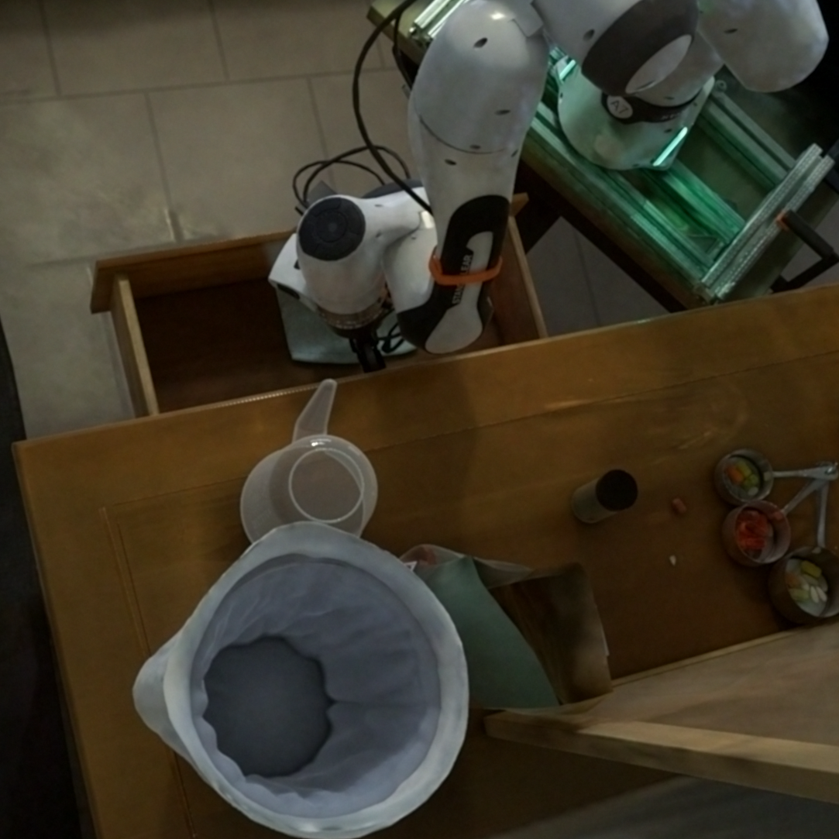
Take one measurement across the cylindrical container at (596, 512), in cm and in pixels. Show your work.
Actual span ≈ 4.1 cm
Edges: (582, 486), (599, 520)
Apparent span = √((599 - 582)² + (520 - 486)²) = 38 px
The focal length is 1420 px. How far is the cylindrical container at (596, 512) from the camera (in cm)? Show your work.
Depth = focal length × actual span / apparent span = 1420 × 4.1 / 38 = 153.2 cm
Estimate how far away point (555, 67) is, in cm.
173.7
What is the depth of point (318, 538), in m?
1.144
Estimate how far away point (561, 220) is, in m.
2.631
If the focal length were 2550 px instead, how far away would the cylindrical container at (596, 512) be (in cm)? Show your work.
Depth = focal length × actual span / apparent span = 2550 × 4.1 / 38 = 275.1 cm
